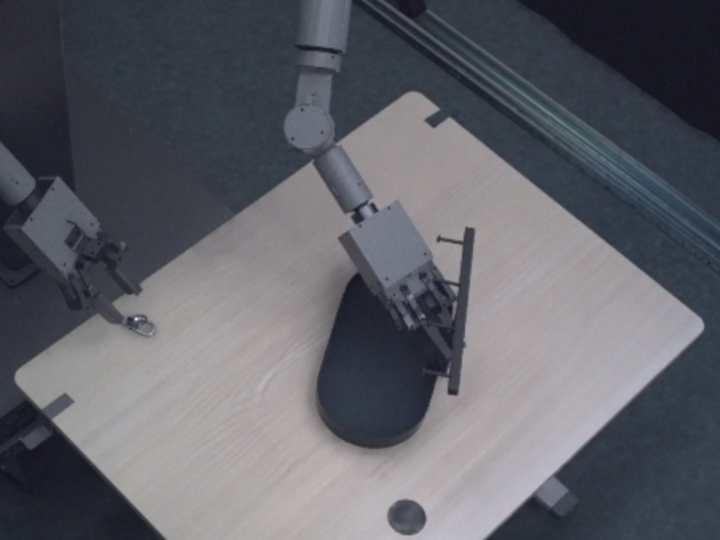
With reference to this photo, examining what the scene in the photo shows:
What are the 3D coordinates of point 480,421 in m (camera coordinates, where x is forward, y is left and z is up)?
(2.014, -0.165, -0.208)

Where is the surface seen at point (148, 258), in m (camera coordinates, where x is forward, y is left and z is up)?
(2.369, 0.342, 0.018)

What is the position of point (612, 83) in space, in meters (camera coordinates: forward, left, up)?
(3.271, -0.561, 0.414)

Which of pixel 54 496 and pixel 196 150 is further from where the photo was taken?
pixel 196 150

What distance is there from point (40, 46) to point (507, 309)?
75.3 centimetres

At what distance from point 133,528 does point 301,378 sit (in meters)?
0.68

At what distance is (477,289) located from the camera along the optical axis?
7.019ft

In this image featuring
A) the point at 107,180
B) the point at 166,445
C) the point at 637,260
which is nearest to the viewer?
the point at 166,445

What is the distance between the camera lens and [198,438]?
1.95 meters

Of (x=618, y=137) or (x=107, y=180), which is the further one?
(x=618, y=137)

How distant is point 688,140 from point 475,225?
3.773 feet

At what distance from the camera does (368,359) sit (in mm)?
2049

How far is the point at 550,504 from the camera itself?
2629mm

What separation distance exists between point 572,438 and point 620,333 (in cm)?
19.6

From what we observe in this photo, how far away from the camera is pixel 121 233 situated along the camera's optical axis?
2.39 m

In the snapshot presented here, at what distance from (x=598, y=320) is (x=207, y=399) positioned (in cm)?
57.9

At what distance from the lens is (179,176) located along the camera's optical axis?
8.109 ft

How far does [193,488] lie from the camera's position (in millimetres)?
1909

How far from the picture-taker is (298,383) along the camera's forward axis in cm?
201.7

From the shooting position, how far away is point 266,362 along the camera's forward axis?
2.03 metres

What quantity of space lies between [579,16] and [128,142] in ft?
3.93

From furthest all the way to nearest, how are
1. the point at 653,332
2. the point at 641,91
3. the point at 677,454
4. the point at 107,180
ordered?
the point at 641,91 → the point at 677,454 → the point at 107,180 → the point at 653,332

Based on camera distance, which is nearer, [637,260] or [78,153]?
[78,153]
